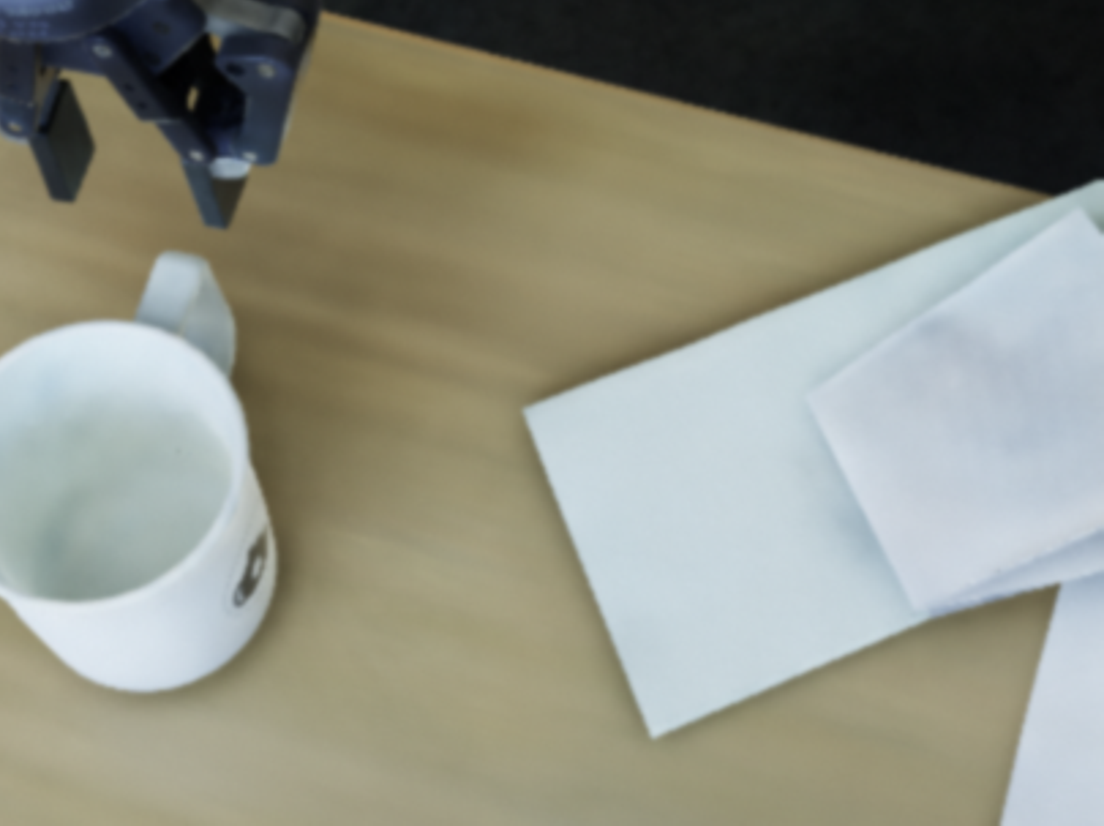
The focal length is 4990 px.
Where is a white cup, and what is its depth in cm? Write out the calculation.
Location: (83, 429)
Edges: (35, 337), (236, 651)
Size in the image = √((236 - 35)² + (651 - 337)²) = 373 px
True size ≈ 11.5 cm
Distance = focal length · true size / size in the image = 4990 · 11.5 / 373 = 153.8 cm
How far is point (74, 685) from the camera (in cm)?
154.2
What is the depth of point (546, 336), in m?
1.563
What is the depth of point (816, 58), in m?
2.432
